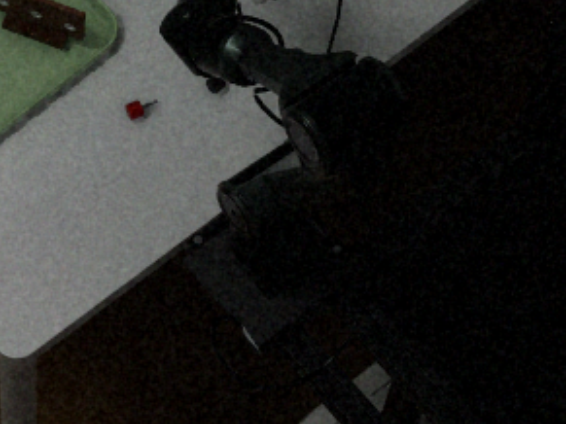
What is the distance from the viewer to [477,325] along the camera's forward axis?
2801 mm

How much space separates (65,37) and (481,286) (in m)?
0.511

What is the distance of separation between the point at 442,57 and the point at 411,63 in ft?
0.146

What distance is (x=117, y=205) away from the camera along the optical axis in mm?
2843

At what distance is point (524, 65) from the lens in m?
3.798

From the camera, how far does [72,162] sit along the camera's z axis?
2.858 metres

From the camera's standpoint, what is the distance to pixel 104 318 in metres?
3.596

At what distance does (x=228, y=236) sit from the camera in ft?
9.068

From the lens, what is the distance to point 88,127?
113.24 inches

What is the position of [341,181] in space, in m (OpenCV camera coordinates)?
(0.051, -0.027, 2.419)

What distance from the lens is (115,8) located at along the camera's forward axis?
293.6 centimetres

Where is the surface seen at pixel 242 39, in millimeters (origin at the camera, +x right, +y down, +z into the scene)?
(-37, -156, 2496)

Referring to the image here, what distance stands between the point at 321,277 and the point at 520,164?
0.882 ft

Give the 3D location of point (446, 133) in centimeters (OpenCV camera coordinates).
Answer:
(22.2, -10.7, 374.6)

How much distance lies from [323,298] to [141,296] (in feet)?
2.936

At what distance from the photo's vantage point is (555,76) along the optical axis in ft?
9.032
